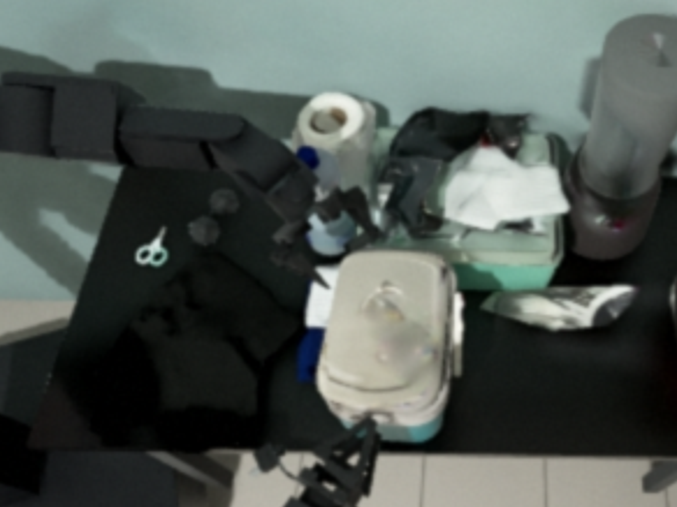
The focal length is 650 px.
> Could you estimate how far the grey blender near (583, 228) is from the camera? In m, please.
1.048 m.
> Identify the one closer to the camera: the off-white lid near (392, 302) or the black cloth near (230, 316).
The off-white lid.
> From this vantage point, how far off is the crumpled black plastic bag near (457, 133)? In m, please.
1.083 m.
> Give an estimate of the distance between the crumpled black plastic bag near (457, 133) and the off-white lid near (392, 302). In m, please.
0.352 m.
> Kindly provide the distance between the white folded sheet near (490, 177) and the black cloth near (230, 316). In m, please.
0.482 m.
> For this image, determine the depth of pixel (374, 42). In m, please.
1.014 m.
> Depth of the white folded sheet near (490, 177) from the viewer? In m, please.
1.041 m.
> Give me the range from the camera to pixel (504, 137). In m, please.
1.074 m.
